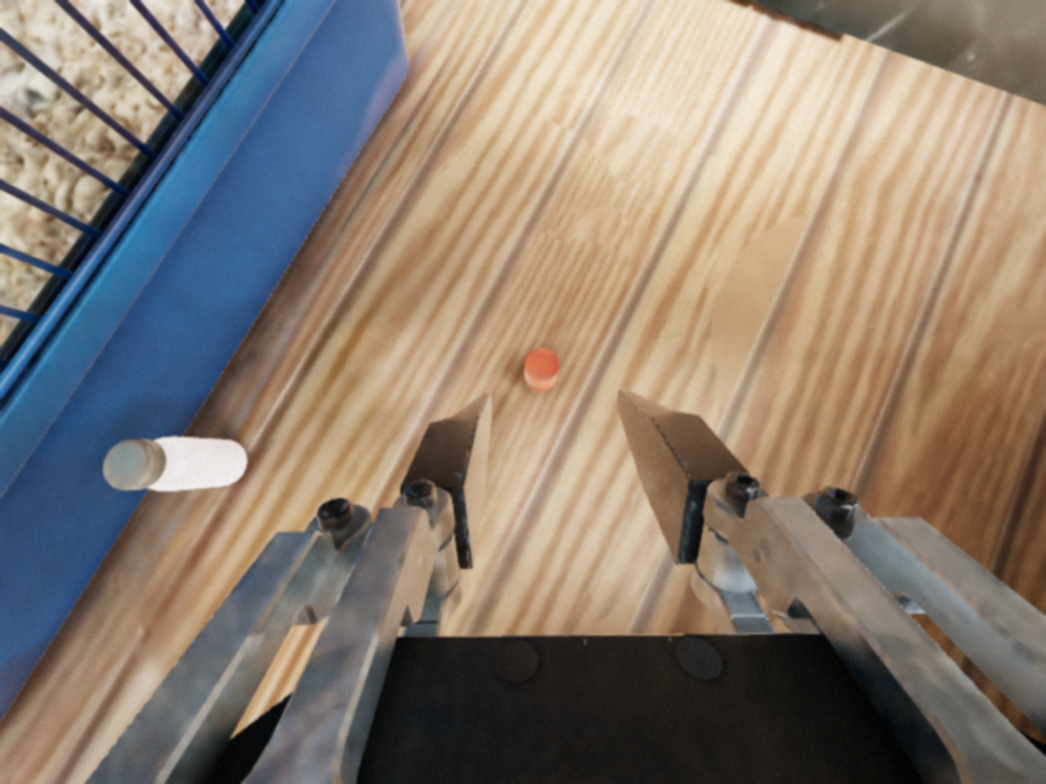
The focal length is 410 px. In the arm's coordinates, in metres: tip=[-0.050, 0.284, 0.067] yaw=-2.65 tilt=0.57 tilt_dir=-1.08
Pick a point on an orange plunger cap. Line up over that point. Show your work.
Orange plunger cap: pixel (548, 373)
Going straight down, the gripper lands at: (546, 420)
Offset right in the image ≈ 0.000 m
Offset up in the image ≈ 0.019 m
Image right, in the arm's axes = (cos(yaw), sin(yaw)) = (cos(-2.65), sin(-2.65)) = (-0.882, -0.472)
Image up, in the arm's axes = (-sin(yaw), cos(yaw)) = (0.472, -0.882)
Move = offset right · image right + offset up · image up = 0.000 · (-0.882, -0.472) + 0.019 · (0.472, -0.882) = (0.009, -0.017) m
New position = tip + move = (-0.050, 0.284) + (0.009, -0.017) = (-0.041, 0.267) m
Distance to move = √(0.009² + (-0.017)²) = 0.019 m
Lined up before the move (within 0.02 m)? 0.019 < 0.02, so yes
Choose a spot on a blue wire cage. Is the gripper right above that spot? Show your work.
Blue wire cage: pixel (221, 230)
Going straight down, the gripper lands at: (546, 420)
Offset right in the image ≈ -0.137 m
Offset up in the image ≈ 0.080 m
Image right, in the arm's axes = (cos(yaw), sin(yaw)) = (cos(-2.65), sin(-2.65)) = (-0.882, -0.472)
Image up, in the arm's axes = (-sin(yaw), cos(yaw)) = (0.472, -0.882)
Move = offset right · image right + offset up · image up = -0.137 · (-0.882, -0.472) + 0.080 · (0.472, -0.882) = (0.159, -0.006) m
New position = tip + move = (-0.050, 0.284) + (0.159, -0.006) = (0.109, 0.278) m
Distance to move = √(0.159² + (-0.006)²) = 0.159 m
Lined up (within 0.02 m)? 0.159 ≥ 0.02, so no
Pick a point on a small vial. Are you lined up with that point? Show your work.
Small vial: pixel (140, 466)
Going straight down, the gripper lands at: (546, 420)
Offset right in the image ≈ -0.158 m
Offset up in the image ≈ -0.018 m
Image right, in the arm's axes = (cos(yaw), sin(yaw)) = (cos(-2.65), sin(-2.65)) = (-0.882, -0.472)
Image up, in the arm's axes = (-sin(yaw), cos(yaw)) = (0.472, -0.882)
Move = offset right · image right + offset up · image up = -0.158 · (-0.882, -0.472) + (-0.018) · (0.472, -0.882) = (0.131, 0.090) m
New position = tip + move = (-0.050, 0.284) + (0.131, 0.090) = (0.081, 0.374) m
Distance to move = √(0.131² + 0.090²) = 0.159 m
Lined up (within 0.02 m)? 0.159 ≥ 0.02, so no
